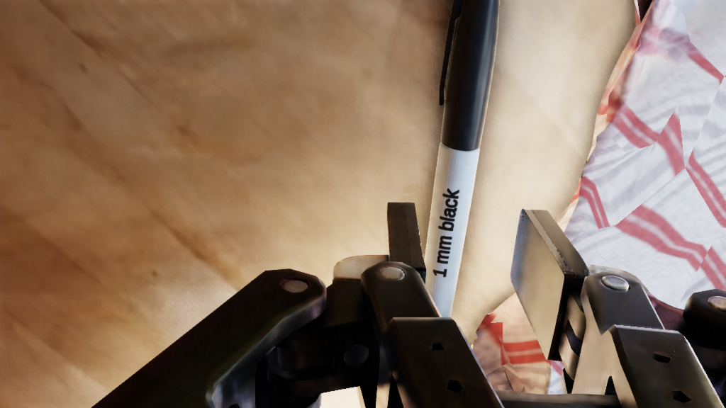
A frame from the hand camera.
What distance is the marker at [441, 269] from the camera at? 20.5 cm
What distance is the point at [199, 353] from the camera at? 9.9 cm
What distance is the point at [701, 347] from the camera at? 11.9 cm
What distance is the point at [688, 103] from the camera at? 18.7 cm
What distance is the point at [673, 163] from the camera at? 19.2 cm
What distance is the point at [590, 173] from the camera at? 19.1 cm
